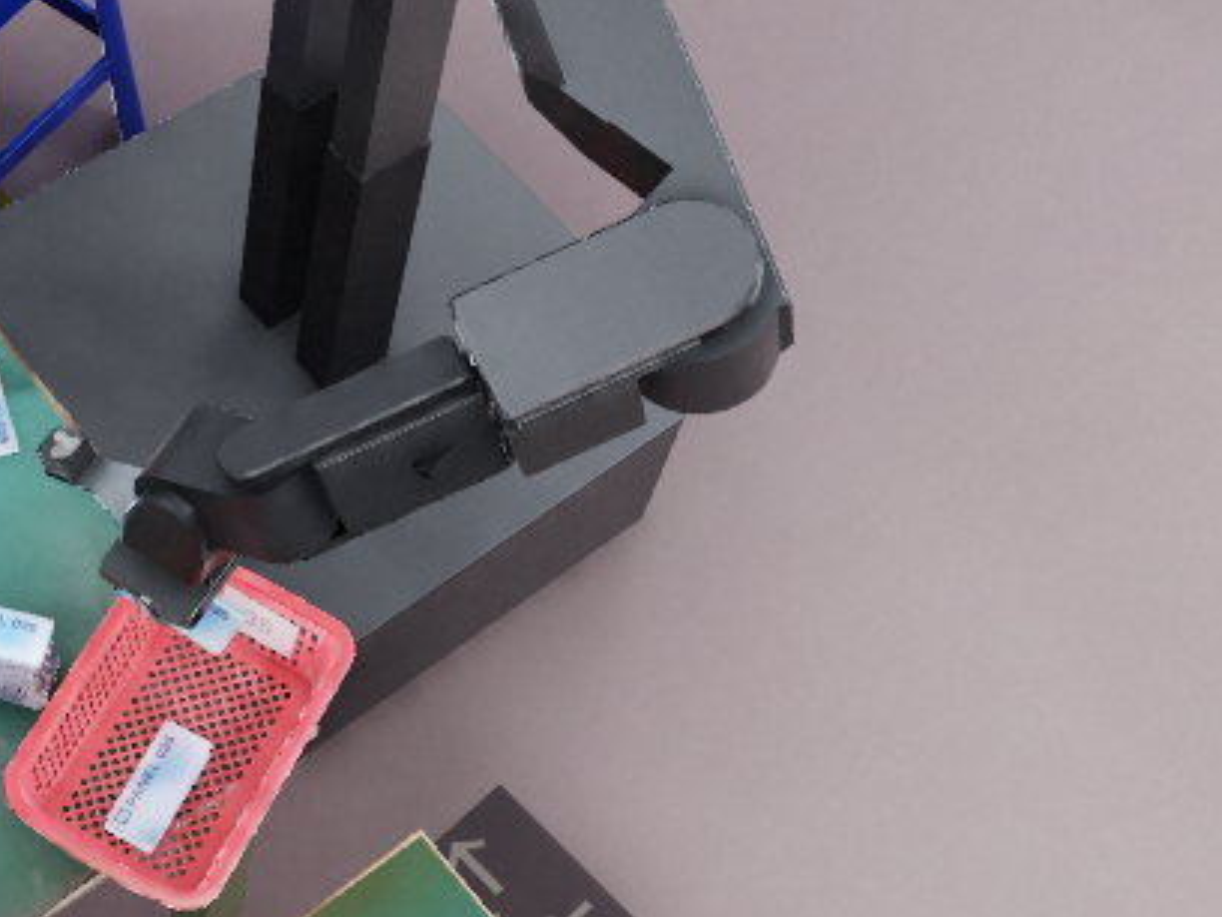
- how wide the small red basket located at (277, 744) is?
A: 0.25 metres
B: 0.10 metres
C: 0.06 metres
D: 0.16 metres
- D
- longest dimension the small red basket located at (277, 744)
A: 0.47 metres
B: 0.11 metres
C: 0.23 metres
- C
